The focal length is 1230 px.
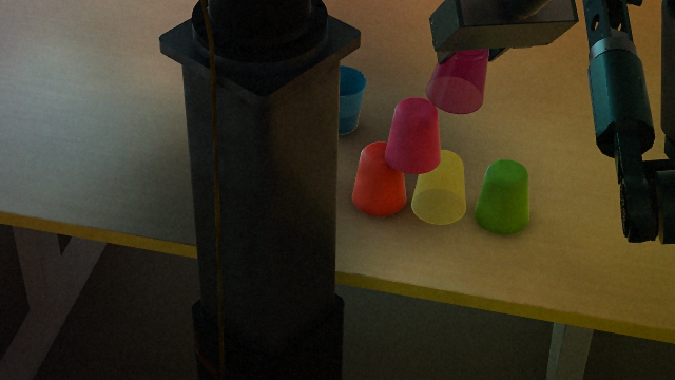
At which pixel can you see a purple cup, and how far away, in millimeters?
(462,72), 1547 millimeters

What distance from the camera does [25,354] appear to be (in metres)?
2.446

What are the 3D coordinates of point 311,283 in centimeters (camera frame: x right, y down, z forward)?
(-3.0, 10.8, 142.4)

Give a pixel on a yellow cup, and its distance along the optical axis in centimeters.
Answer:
(441, 205), 168.6 centimeters

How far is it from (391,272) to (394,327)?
941 millimetres

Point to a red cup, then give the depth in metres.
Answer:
[373, 184], 1.687 metres

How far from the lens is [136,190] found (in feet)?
5.734

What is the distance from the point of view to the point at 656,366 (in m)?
2.488

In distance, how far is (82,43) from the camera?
2.017 m

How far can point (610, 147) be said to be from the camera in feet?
3.741

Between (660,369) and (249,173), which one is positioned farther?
(660,369)

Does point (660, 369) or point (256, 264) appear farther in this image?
point (660, 369)

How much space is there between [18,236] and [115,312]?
0.990 feet

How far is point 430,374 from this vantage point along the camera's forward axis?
2.464 meters

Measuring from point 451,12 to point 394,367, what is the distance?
120.6 centimetres

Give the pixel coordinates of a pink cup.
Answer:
[408,126]

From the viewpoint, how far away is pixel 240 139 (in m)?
1.242

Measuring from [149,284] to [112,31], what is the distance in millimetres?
753

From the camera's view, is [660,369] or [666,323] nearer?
[666,323]

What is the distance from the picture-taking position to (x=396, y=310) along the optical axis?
102.04 inches

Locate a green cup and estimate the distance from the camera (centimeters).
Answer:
(499, 201), 166.2 centimeters

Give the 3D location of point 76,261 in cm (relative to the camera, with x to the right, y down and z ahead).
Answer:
(-55.9, 15.3, 264.4)
